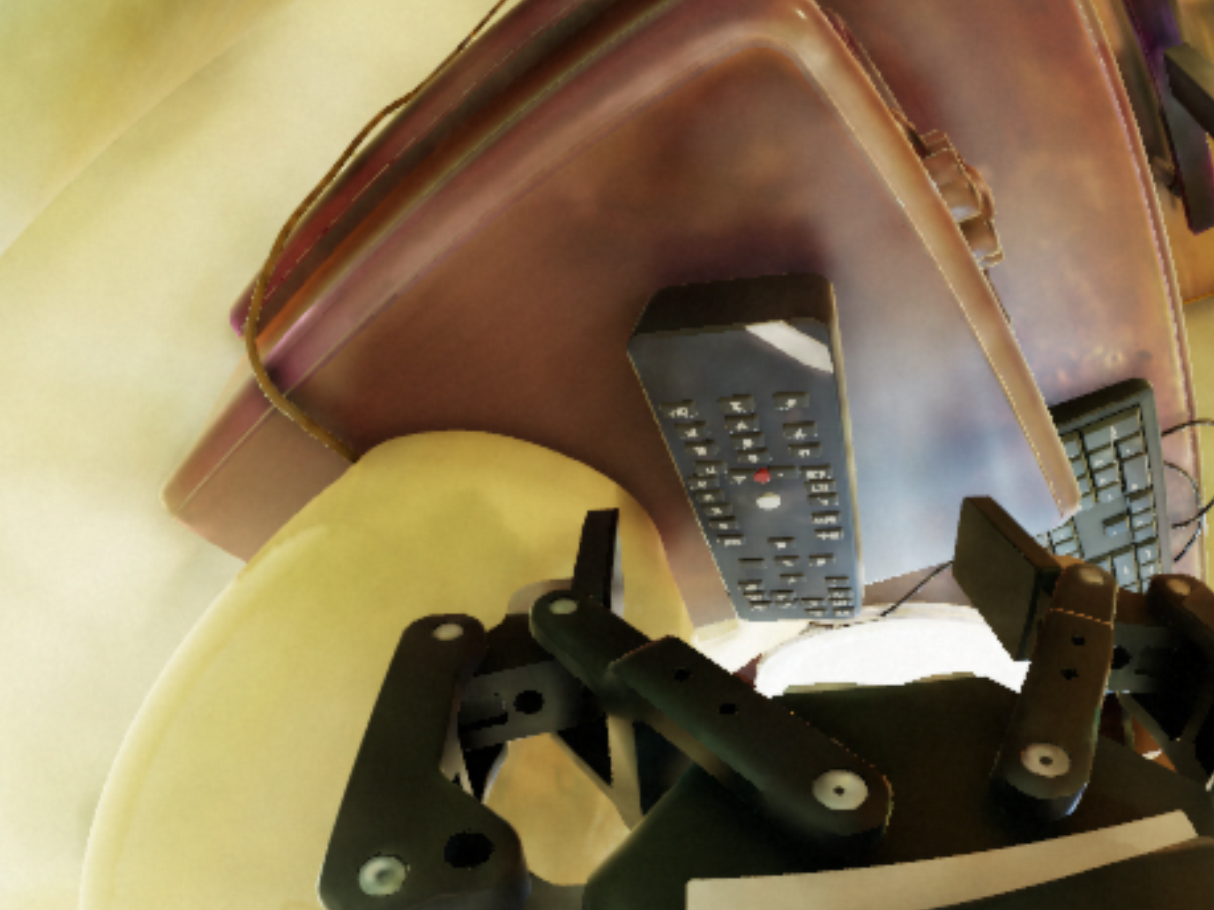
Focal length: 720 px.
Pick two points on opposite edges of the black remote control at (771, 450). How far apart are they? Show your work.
Real size ≈ 5.3 cm
Opposite edges: (672, 462), (851, 441)
Apparent size = √((851 - 672)² + (462 - 441)²) = 180 px
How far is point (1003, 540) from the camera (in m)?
0.137
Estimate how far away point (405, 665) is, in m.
0.102
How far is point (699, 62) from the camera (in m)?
0.137
